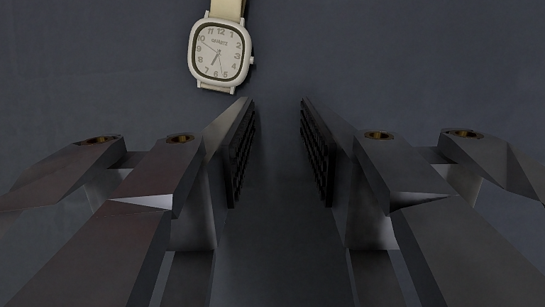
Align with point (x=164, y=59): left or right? That's left.
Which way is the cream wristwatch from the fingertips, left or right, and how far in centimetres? My estimate is 3.1 centimetres left.
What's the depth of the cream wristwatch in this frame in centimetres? Around 13.3 centimetres.
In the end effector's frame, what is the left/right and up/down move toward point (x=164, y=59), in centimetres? Move 6.9 centimetres left and 2.9 centimetres up.
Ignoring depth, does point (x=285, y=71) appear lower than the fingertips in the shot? No.
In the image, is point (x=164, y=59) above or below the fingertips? Point (x=164, y=59) appears above the fingertips in the image.
